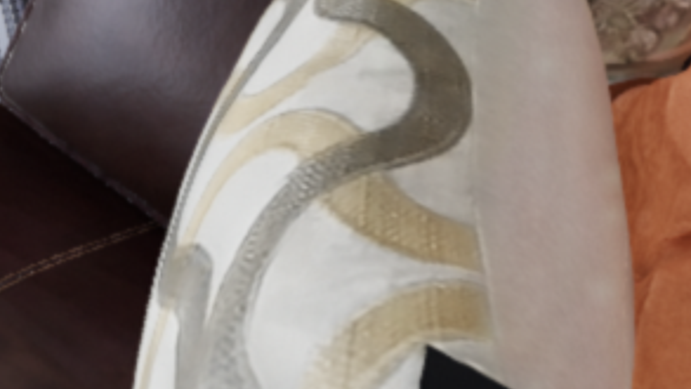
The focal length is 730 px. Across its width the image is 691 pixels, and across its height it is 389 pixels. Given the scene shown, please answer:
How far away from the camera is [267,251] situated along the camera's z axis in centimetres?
19.9

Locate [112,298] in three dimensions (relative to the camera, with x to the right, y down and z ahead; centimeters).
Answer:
(-18.0, 8.1, 60.0)

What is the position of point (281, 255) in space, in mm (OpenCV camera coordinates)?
(-16, 16, 193)

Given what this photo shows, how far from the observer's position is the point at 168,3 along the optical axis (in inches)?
26.52

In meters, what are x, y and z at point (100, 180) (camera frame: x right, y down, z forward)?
(-0.243, -0.014, 0.776)

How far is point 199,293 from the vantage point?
0.709 ft

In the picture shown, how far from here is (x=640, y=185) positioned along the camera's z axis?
0.362m

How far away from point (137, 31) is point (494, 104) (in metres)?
0.511

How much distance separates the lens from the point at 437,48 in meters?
0.270

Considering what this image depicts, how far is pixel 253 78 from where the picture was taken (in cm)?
30.7

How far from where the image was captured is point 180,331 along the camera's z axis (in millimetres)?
217

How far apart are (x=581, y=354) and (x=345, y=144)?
0.301 ft

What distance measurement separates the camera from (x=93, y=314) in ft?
1.883

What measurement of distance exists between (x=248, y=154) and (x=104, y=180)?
1.744 feet

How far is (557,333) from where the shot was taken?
0.171 m
